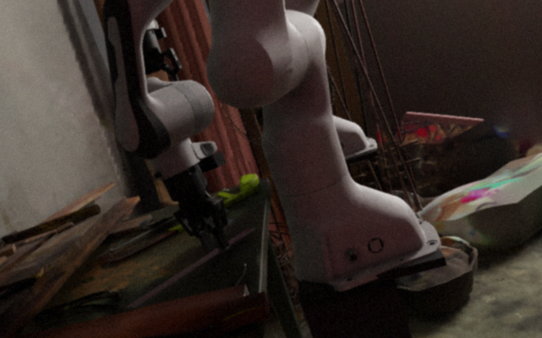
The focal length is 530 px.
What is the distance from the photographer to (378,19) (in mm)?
2634

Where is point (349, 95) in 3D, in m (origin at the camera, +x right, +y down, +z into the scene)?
(0.380, -0.359, 2.659)

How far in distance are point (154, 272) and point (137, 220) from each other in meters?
0.39

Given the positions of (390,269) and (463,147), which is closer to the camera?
(390,269)

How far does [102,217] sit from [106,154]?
1141 mm

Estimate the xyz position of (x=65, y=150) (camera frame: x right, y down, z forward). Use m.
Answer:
(-0.820, -0.076, 2.090)

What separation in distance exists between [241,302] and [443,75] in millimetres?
2140

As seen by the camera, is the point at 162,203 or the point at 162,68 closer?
the point at 162,68

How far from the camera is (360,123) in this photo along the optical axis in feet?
8.77

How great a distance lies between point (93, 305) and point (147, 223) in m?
0.44

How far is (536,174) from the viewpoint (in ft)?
7.18

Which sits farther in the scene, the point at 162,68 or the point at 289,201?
the point at 162,68

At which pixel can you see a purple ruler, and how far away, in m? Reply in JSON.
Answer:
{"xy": [139, 302], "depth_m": 0.877}

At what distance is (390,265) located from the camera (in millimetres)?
758

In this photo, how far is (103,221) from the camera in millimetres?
1411

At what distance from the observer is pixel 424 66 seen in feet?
8.60

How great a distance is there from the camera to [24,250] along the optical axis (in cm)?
136.2

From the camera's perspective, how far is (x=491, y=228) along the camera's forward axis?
2.06 m
